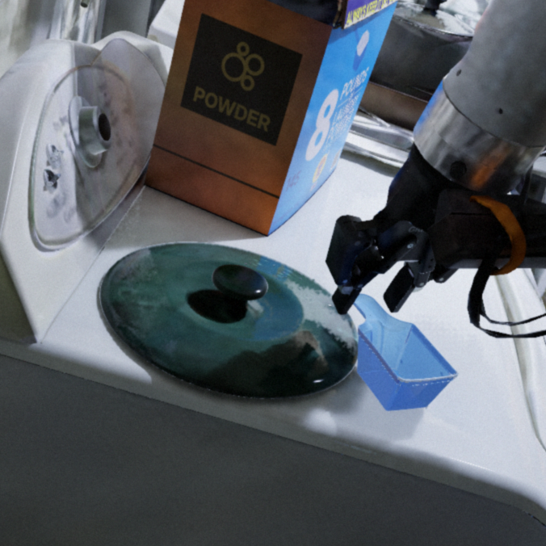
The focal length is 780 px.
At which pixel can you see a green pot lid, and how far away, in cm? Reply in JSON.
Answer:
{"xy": [202, 308], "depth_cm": 70.4}

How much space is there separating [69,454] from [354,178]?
23.88 inches

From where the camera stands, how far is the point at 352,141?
3.929 ft

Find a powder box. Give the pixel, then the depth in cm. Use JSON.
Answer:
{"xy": [234, 152], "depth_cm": 86.3}

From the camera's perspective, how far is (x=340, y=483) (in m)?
0.646

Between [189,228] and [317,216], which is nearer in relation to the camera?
[189,228]

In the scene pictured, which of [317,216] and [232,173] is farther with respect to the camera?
[317,216]

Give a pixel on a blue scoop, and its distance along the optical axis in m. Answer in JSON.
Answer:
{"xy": [401, 363], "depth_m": 0.716}

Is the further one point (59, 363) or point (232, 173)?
point (232, 173)

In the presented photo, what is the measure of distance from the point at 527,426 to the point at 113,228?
0.446 m

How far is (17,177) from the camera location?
2.054 ft

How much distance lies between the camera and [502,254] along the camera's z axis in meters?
0.555

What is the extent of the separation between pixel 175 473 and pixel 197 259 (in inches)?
8.43

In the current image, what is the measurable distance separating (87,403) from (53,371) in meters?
0.039

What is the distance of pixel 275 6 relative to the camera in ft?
2.596

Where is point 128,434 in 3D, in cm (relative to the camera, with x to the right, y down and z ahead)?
(-12.2, 13.6, 64.8)

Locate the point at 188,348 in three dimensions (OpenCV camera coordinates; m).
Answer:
(-0.070, 0.063, 0.647)

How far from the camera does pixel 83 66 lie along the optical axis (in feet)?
2.575

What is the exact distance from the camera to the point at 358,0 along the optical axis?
2.610ft

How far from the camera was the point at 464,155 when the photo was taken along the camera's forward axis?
1.833 feet
